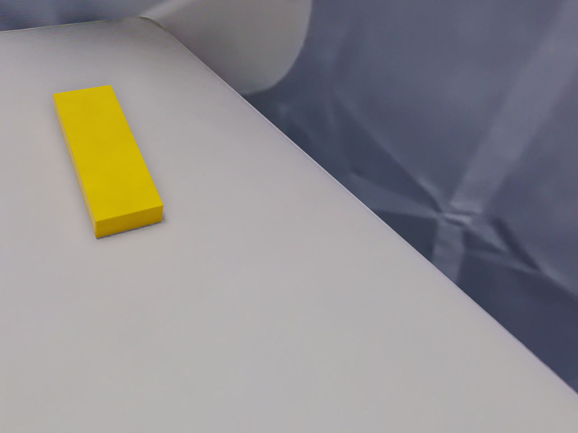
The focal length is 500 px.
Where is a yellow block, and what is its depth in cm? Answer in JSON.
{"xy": [90, 142], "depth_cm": 24.7}
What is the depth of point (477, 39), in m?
0.26
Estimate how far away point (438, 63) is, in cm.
28.5
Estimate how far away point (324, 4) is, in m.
0.33
